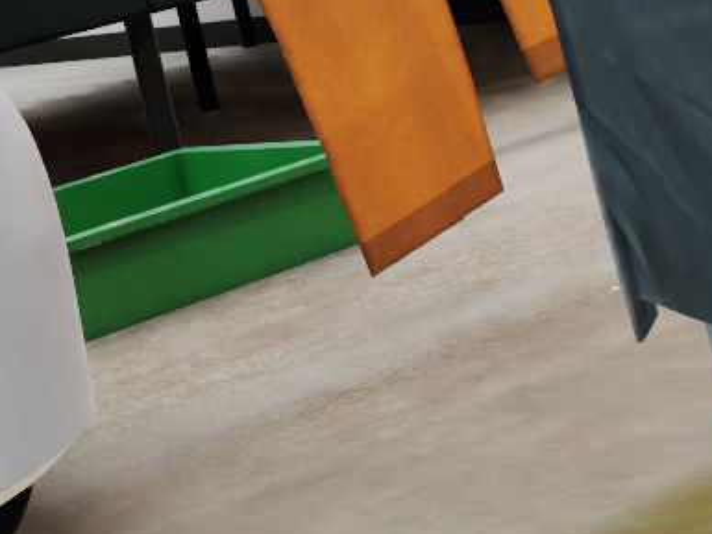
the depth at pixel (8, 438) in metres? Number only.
1.08
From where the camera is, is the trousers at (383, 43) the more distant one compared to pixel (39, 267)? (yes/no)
Yes.
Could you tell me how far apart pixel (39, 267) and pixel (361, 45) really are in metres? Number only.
0.40
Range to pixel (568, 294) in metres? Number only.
1.53
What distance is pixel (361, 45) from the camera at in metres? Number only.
1.46
